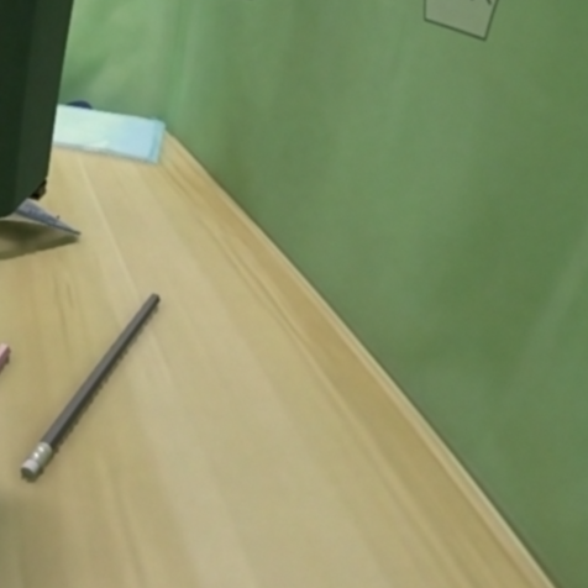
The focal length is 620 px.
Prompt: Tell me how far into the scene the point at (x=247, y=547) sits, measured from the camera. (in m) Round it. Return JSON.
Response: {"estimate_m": 0.25}

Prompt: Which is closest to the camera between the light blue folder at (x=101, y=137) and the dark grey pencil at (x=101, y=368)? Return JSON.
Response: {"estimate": "dark grey pencil"}

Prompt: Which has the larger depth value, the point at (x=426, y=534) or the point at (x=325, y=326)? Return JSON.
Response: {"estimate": "point at (x=325, y=326)"}

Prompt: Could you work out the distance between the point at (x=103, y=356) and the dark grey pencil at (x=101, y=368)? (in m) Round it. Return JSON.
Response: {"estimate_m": 0.02}

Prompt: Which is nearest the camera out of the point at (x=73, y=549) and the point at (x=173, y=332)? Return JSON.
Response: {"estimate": "point at (x=73, y=549)"}

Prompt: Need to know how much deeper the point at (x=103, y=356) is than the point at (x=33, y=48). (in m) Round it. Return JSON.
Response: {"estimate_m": 0.19}

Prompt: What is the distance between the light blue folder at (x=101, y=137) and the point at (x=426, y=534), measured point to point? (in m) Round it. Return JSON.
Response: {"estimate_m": 0.63}

